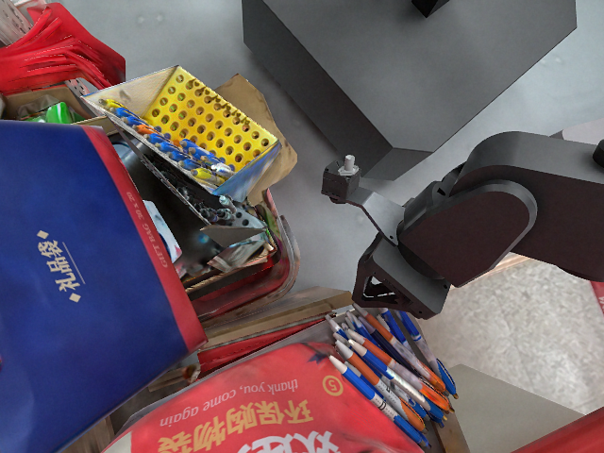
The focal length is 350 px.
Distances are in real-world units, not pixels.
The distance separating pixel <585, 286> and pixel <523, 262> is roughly 19.5 centimeters.
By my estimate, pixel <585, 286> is 101.3 centimeters from the camera.
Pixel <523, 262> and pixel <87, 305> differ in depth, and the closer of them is pixel <87, 305>.
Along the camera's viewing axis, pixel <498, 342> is 95.4 centimeters out.
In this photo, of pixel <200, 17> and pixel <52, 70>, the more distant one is pixel <200, 17>.
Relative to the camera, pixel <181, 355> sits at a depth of 39.2 centimeters.
